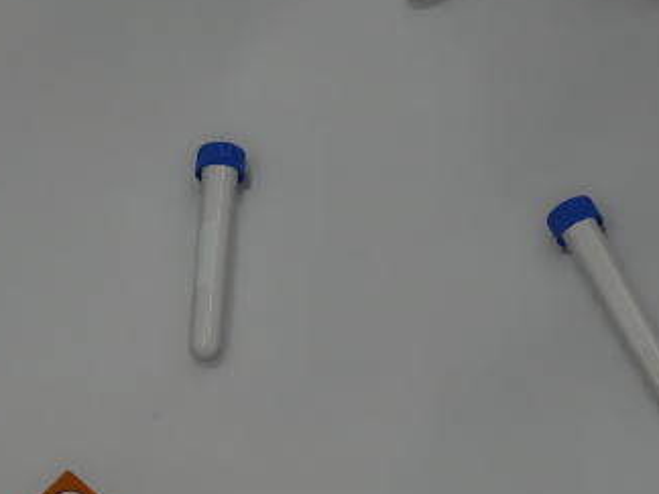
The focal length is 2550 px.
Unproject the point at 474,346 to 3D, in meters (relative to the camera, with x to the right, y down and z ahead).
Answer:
(0.061, 0.042, 1.076)

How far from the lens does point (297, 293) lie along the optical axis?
3.591ft

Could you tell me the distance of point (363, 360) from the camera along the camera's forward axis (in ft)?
3.532

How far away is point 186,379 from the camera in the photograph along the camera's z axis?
1079 mm

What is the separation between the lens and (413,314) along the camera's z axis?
108.5 cm

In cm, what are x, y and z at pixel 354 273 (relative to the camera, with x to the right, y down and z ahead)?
(1.1, 1.1, 109.7)

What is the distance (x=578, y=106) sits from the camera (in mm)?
1129

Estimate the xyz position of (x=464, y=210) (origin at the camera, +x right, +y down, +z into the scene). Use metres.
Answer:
(0.058, -0.016, 1.108)

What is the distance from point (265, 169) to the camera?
3.693 feet

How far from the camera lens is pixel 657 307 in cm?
107.8

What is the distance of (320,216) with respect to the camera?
111.2 centimetres

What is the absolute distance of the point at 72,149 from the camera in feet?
3.736

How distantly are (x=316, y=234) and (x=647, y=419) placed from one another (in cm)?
16.5

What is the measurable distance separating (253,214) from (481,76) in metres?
0.120
